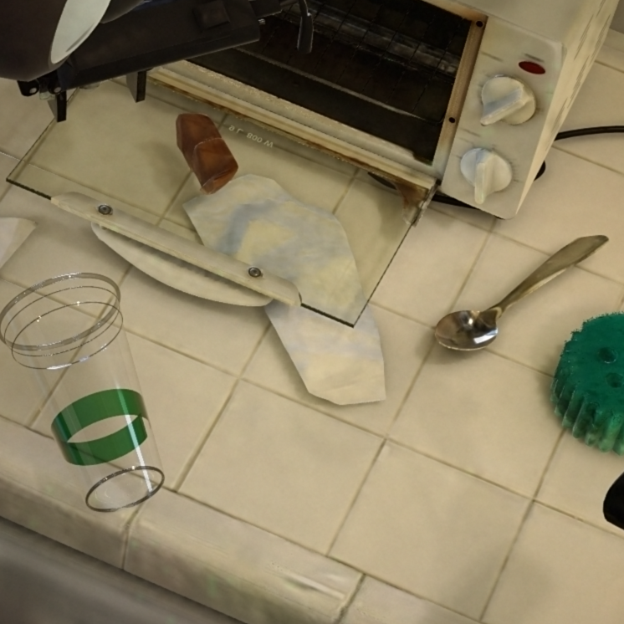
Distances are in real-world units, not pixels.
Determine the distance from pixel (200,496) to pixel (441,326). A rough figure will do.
Roughly 0.2m.
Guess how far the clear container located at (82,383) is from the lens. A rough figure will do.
Roughly 1.6m.
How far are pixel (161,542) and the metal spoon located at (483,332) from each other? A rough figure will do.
Roughly 0.3m.
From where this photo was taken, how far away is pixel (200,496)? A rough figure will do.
Roughly 1.7m.
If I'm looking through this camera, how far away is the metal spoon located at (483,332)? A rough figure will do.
Roughly 1.8m.
